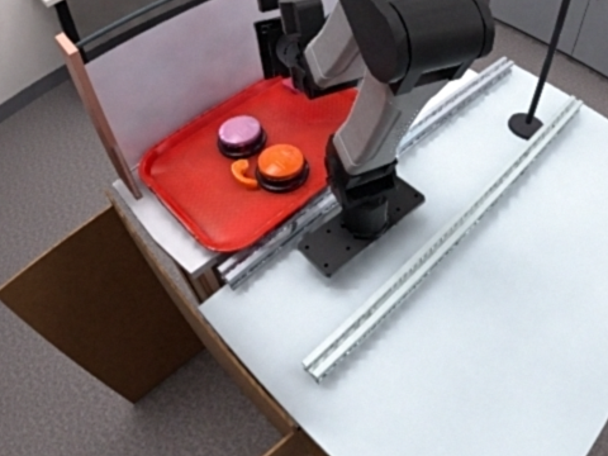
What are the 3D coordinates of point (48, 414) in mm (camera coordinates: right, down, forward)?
(-846, 593, 1242)

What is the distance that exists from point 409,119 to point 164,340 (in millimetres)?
992

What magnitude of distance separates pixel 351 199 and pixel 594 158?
0.54m

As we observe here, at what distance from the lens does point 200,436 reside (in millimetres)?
1188

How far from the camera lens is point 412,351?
0.57 meters

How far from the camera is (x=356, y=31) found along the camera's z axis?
1.101 feet

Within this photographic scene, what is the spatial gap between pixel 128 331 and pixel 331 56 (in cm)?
86.8

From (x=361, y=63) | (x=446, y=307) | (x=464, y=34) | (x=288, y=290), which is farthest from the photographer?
(x=288, y=290)

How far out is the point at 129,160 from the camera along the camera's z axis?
30.06 inches

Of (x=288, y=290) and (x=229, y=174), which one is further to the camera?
(x=229, y=174)

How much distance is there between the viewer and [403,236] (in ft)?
2.22

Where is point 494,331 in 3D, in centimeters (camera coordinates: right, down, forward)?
(25.7, 14.2, 56.9)

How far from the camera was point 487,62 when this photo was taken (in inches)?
85.45

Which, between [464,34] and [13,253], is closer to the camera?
[464,34]

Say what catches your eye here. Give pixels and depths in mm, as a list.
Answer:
- brown rectangular panel (151, 331): 1121 mm
- pink button (233, 146): 742 mm
- orange button (278, 170): 684 mm

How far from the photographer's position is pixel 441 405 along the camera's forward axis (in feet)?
1.70

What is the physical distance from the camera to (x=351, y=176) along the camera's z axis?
532mm

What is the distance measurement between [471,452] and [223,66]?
29.01 inches
